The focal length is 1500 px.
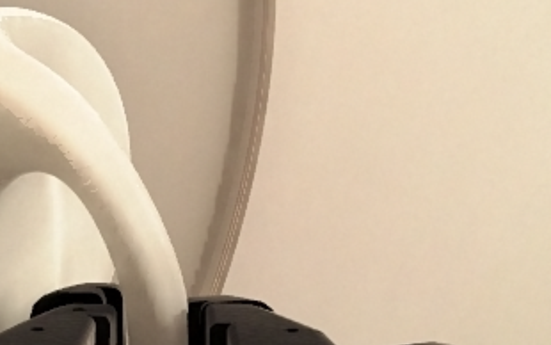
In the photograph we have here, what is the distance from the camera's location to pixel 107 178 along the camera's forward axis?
0.17 metres

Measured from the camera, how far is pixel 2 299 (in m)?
0.19

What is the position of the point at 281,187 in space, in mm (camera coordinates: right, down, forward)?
(1, 3, 303)

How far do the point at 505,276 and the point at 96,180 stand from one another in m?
0.28

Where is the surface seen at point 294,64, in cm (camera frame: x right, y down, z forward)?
(0.4, -2.1, 29.3)

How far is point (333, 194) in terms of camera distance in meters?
0.32

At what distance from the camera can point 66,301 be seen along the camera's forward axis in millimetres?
187

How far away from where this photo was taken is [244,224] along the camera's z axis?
0.29 meters

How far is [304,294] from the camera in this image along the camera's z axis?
32.6cm

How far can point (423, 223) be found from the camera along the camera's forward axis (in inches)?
14.66

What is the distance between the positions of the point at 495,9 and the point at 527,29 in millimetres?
26

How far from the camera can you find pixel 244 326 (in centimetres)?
16.9

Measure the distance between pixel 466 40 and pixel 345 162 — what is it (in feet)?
0.19

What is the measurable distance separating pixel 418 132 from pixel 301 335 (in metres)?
0.19

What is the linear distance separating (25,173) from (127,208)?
1.3 cm

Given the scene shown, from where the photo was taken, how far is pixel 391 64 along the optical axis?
0.33 m

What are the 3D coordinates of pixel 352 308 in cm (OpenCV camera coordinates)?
(1.8, 3.1, 35.0)
